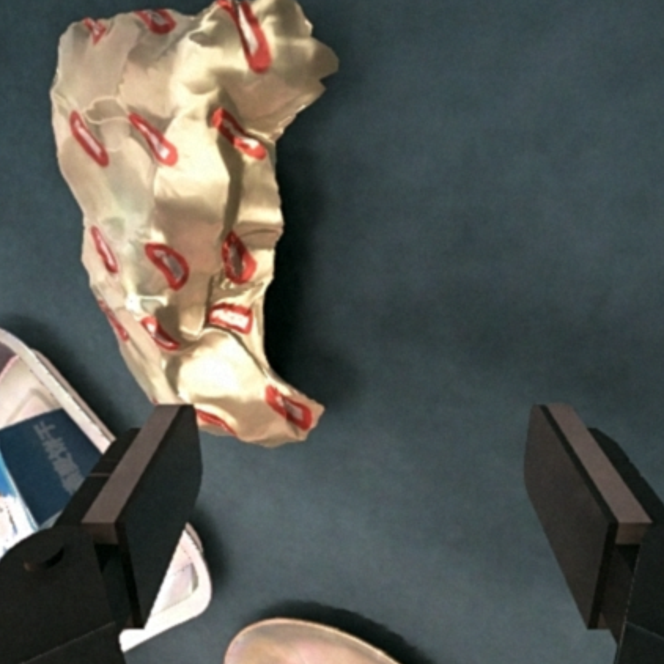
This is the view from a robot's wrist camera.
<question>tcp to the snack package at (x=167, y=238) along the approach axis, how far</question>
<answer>6.0 cm.</answer>
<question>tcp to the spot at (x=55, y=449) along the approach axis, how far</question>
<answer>11.7 cm.</answer>
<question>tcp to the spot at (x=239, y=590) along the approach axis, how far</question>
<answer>11.1 cm.</answer>
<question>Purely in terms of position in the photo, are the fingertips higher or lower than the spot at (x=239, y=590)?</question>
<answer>In the photo, the fingertips appear higher than the spot at (x=239, y=590).</answer>
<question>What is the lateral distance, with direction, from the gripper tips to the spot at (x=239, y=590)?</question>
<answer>6.1 cm to the left, approximately.</answer>
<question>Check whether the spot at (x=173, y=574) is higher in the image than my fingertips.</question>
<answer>No.</answer>
